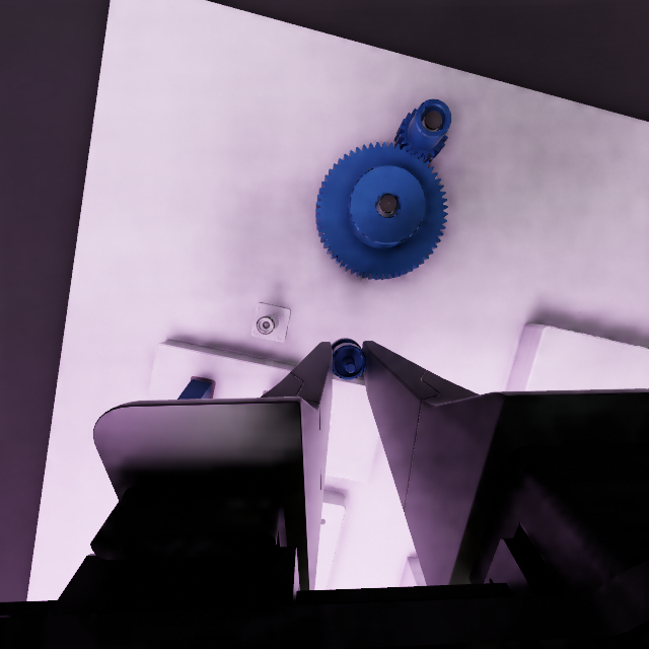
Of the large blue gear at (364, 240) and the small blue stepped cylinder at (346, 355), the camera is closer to the small blue stepped cylinder.
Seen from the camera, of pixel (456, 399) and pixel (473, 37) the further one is pixel (473, 37).
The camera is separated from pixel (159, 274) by 13.9 centimeters.
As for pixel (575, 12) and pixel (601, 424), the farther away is pixel (575, 12).
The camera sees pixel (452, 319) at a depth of 14.6 centimeters.
